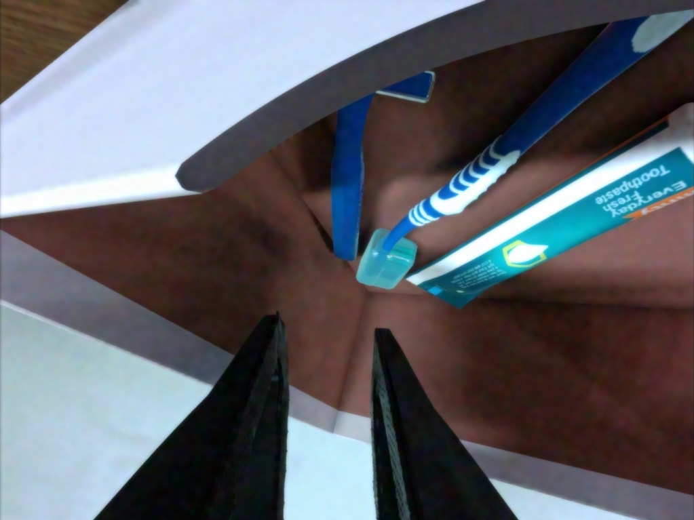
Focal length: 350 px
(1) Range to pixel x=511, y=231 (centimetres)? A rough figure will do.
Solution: 13 cm or so.
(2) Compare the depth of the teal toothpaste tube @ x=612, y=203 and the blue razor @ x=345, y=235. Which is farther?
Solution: The more distant is the blue razor.
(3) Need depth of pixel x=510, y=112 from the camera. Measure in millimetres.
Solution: Close to 104 mm.
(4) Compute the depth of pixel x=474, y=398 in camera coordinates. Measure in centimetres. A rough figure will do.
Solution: Roughly 18 cm.
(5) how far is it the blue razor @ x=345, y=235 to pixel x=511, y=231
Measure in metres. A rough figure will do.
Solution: Roughly 0.07 m in a straight line.
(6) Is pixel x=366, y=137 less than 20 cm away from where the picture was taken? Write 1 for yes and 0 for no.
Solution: 1
